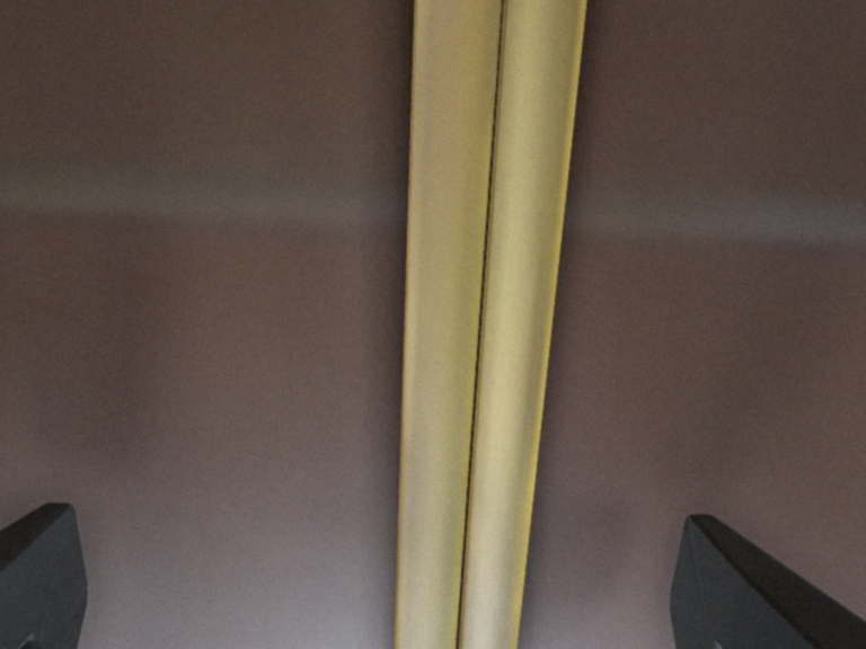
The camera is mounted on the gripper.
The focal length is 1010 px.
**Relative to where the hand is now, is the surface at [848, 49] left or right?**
right

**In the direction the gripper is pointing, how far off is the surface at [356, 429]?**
about 0.6 cm

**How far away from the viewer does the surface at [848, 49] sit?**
about 9.5 cm

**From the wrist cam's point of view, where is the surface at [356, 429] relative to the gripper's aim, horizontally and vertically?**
left 0.3 cm, then up 1.2 cm

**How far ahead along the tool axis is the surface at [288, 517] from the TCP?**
about 0.6 cm

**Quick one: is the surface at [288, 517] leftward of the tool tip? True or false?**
true

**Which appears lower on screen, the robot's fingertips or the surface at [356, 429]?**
the robot's fingertips

